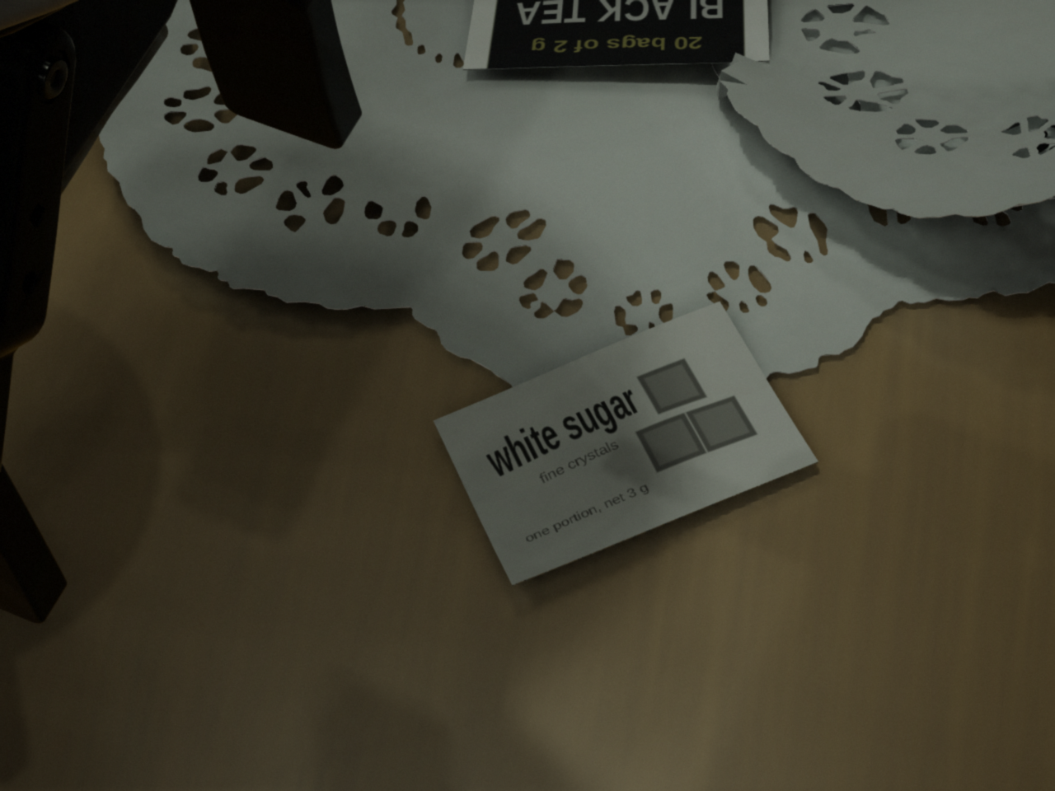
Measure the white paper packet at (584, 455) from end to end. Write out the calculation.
Real size: about 5.5 cm
Edge pixels: (471, 501), (768, 381)
Size in the image = sqrt((768 - 471)^2 + (501 - 381)^2) = 320 px
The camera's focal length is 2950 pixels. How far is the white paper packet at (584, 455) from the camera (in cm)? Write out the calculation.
Distance from the camera = focal length * real size / size in the image = 2950 * 5.5 / 320 = 50.7 cm
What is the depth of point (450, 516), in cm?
50.4
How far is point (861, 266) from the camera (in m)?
0.521
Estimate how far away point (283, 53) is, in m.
0.435
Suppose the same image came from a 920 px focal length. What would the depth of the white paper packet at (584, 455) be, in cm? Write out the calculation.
Distance from the camera = focal length * real size / size in the image = 920 * 5.5 / 320 = 15.8 cm
